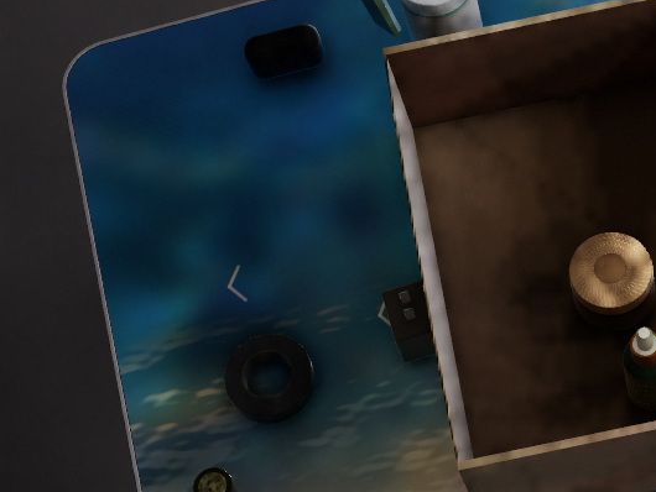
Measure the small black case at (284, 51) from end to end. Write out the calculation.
Actual span ≈ 5.4 cm
Endpoints: (246, 61), (321, 42)
Span in pixels = √((321 - 246)² + (61 - 42)²) = 77 px
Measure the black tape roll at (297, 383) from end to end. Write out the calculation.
Actual span ≈ 6.1 cm
Endpoints: (249, 338), (289, 418)
Span in pixels = √((289 - 249)² + (418 - 338)²) = 89 px
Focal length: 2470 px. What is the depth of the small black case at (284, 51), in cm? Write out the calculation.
Depth = focal length · actual span / span in pixels = 2470 · 5.4 / 77 = 173.2 cm
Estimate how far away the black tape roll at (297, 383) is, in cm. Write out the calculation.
Depth = focal length · actual span / span in pixels = 2470 · 6.1 / 89 = 169.3 cm
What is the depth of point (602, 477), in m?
1.549
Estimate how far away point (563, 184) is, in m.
1.689
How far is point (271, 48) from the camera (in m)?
1.721
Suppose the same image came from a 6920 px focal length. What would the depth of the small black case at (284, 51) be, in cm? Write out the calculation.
Depth = focal length · actual span / span in pixels = 6920 · 5.4 / 77 = 485.3 cm
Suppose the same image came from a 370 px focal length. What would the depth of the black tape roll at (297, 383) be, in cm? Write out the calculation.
Depth = focal length · actual span / span in pixels = 370 · 6.1 / 89 = 25.4 cm
